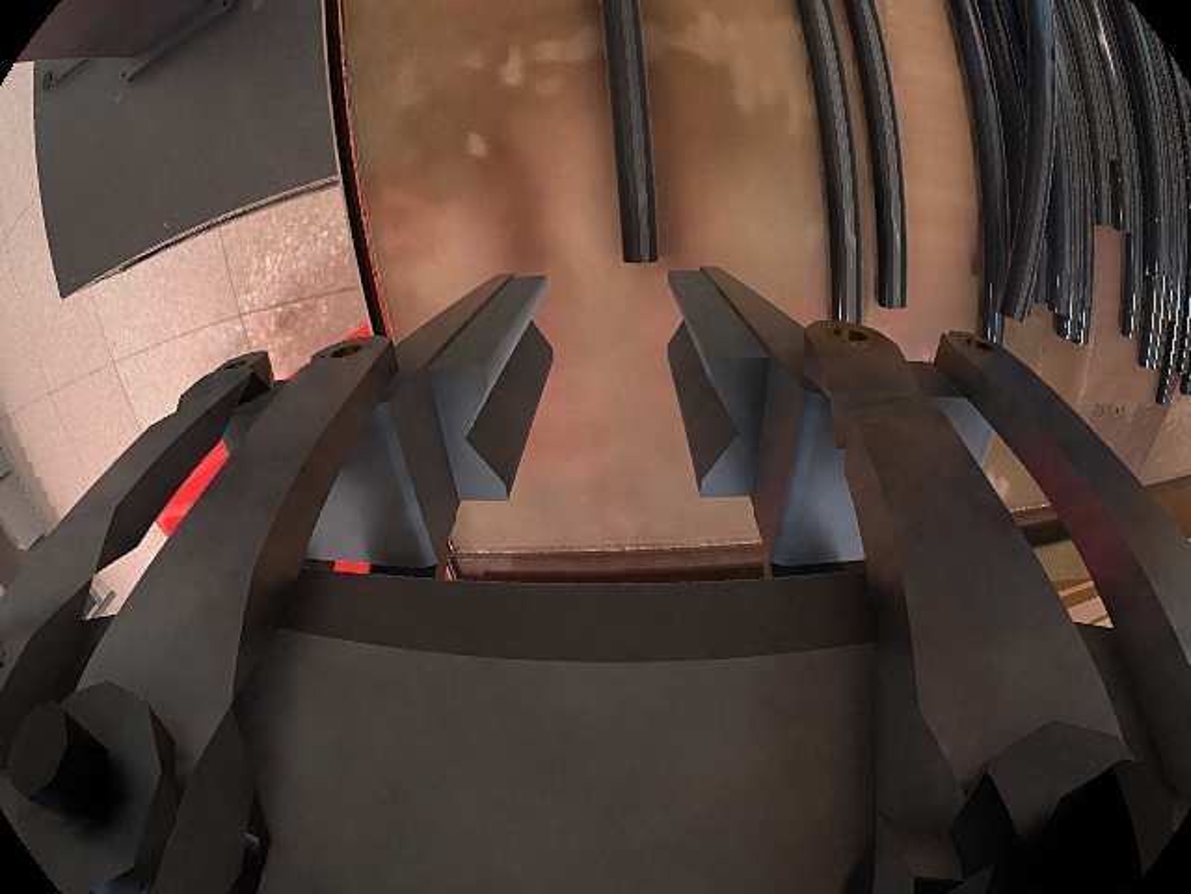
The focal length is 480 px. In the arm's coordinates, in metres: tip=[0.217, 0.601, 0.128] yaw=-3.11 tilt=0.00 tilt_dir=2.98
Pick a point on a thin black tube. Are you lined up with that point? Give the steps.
Thin black tube: pixel (626, 34)
Where the gripper would land: (610, 285)
Offset right in the image: about 0.007 m
Offset up in the image: about 0.072 m
Image right, in the arm's axes = (cos(yaw), sin(yaw)) = (cos(-3.11), sin(-3.11)) = (-1.000, -0.032)
Image up, in the arm's axes = (-sin(yaw), cos(yaw)) = (0.032, -1.000)
Move = offset right * image right + offset up * image up = 0.007 * (-1.000, -0.032) + 0.072 * (0.032, -1.000) = (-0.005, -0.072) m
Goal = tip + move = (0.217, 0.601) + (-0.005, -0.072) = (0.212, 0.529) m
Length of the move = sqrt((-0.005)^2 + (-0.072)^2) = 0.072 m
Lined up (within 0.02 m)? 0.072 >= 0.02, so no
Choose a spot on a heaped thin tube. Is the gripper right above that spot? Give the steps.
Heaped thin tube: pixel (985, 123)
Where the gripper would land: (610, 285)
Offset right in the image: about 0.121 m
Offset up in the image: about 0.064 m
Image right, in the arm's axes = (cos(yaw), sin(yaw)) = (cos(-3.11), sin(-3.11)) = (-1.000, -0.032)
Image up, in the arm's axes = (-sin(yaw), cos(yaw)) = (0.032, -1.000)
Move = offset right * image right + offset up * image up = 0.121 * (-1.000, -0.032) + 0.064 * (0.032, -1.000) = (-0.119, -0.068) m
Goal = tip + move = (0.217, 0.601) + (-0.119, -0.068) = (0.098, 0.533) m
Length of the move = sqrt((-0.119)^2 + (-0.068)^2) = 0.137 m
Lined up (within 0.02 m)? 0.137 >= 0.02, so no
